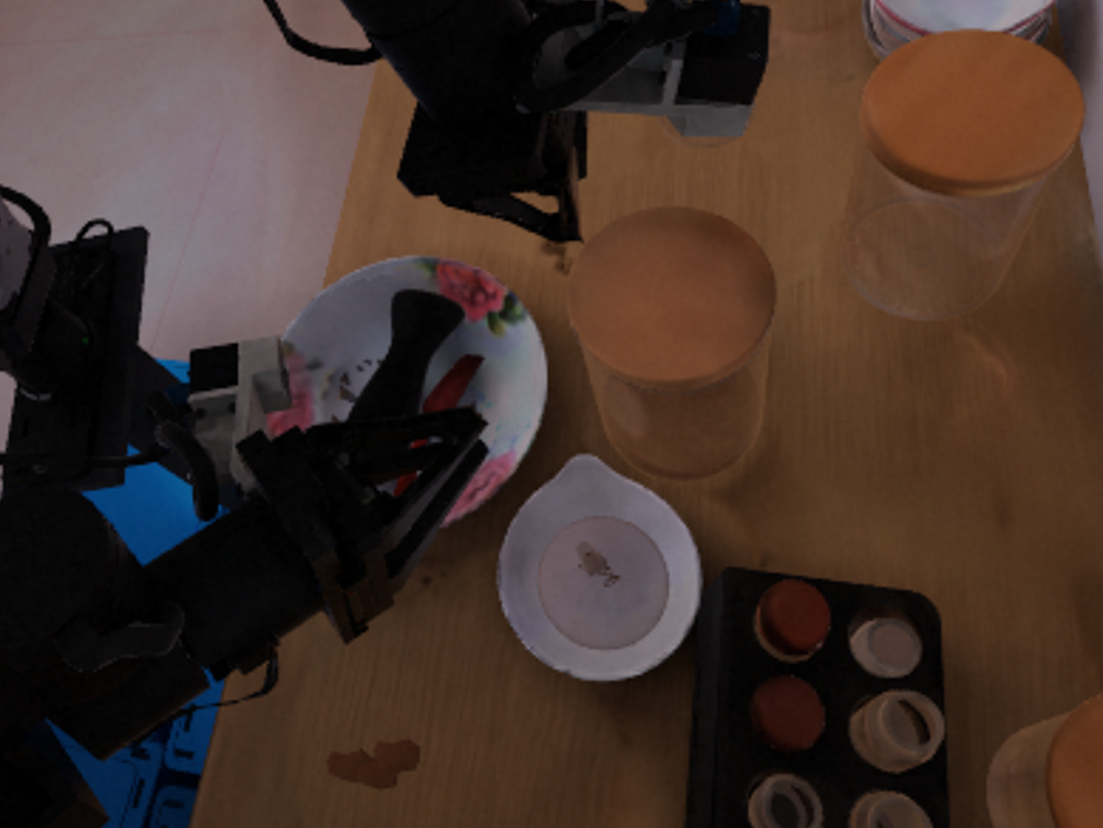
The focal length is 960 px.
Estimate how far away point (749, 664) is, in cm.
46.0
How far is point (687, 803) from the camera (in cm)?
50.6
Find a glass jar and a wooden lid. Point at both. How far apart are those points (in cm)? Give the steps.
Glass jar: at (922, 231), depth: about 52.3 cm
Wooden lid: at (681, 282), depth: about 48.4 cm
Difference across the image: about 14.4 cm
Depth difference = 52.3 - 48.4 = 3.9 cm
Straight-line distance = sqrt(difference across the image^2 + depth difference^2) = sqrt(14.4^2 + 3.9^2) = 14.9 cm
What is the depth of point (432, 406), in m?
0.627
